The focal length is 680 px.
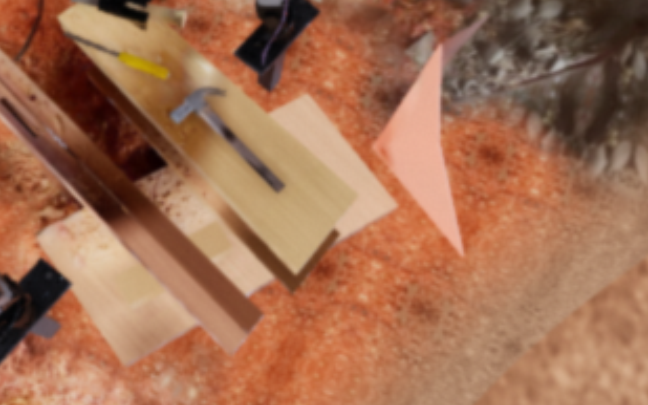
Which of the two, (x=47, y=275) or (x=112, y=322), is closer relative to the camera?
(x=47, y=275)

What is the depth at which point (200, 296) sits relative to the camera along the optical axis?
1365mm

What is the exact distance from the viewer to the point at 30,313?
48.66 inches

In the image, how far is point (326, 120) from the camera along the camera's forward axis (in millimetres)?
1701

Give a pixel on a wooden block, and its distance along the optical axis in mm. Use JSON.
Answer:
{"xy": [145, 286], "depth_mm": 1431}

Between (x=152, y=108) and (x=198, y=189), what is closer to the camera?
(x=152, y=108)

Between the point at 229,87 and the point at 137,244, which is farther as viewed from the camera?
the point at 229,87

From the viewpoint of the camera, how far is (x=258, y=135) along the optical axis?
145.5 cm

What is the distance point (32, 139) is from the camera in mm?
1398

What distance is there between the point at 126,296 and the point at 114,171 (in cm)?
26.7

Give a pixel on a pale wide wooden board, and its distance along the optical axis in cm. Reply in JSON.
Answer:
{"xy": [292, 217], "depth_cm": 141.6}

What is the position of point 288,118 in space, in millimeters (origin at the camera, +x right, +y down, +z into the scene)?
(-90, -207, 1685)

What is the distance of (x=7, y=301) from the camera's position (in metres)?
1.106

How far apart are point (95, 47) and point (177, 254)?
1.588 feet

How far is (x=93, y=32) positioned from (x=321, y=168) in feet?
1.903

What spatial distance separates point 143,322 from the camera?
1.483 meters

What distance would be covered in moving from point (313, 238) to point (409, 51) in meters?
0.694

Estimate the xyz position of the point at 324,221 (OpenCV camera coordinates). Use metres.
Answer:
(-0.001, 0.039, 1.424)

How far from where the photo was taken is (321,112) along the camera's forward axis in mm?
1705
